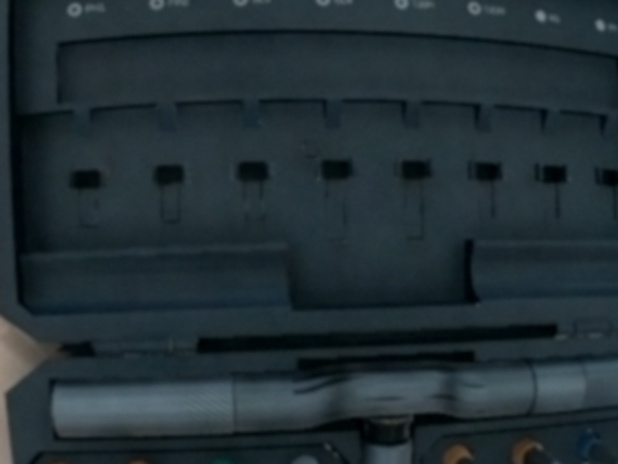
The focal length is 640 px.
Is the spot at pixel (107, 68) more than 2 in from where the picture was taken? yes
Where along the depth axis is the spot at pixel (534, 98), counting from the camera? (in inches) 6 in
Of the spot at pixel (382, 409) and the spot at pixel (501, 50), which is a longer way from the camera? the spot at pixel (501, 50)
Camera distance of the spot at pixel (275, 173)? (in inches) 5 in
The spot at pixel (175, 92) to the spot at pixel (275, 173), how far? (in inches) 1 in
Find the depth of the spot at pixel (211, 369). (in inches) 5 in
